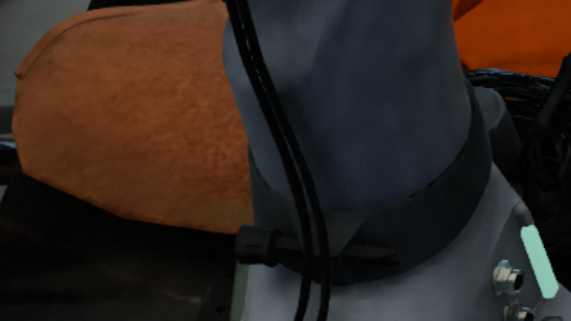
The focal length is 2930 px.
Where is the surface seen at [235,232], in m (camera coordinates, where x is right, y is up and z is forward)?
(-0.028, -0.040, 1.632)

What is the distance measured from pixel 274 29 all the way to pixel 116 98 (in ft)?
1.158

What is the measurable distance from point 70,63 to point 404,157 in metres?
0.385

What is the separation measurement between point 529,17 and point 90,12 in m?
0.260

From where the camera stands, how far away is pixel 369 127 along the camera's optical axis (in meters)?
1.378

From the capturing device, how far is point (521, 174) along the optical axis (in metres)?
1.621

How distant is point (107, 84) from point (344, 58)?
15.88 inches

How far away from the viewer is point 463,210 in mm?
1437

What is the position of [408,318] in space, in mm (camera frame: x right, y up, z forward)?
(60, -77, 1431)

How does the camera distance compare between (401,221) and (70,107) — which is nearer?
(401,221)

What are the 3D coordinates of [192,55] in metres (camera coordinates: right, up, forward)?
(-0.054, 0.062, 1.718)

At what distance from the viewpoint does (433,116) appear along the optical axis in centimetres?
139.7

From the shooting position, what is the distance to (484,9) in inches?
68.70

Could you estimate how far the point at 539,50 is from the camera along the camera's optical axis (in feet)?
5.594

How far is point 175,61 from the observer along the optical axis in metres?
1.715

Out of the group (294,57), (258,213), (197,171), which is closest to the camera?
(294,57)

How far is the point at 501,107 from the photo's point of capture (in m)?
1.614

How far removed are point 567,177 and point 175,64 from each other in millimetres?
250

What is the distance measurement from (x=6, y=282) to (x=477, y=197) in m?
0.387

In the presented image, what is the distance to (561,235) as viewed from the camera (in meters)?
1.605

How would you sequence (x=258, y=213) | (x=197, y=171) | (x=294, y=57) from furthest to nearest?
(x=197, y=171), (x=258, y=213), (x=294, y=57)

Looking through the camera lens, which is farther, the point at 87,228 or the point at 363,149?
the point at 87,228
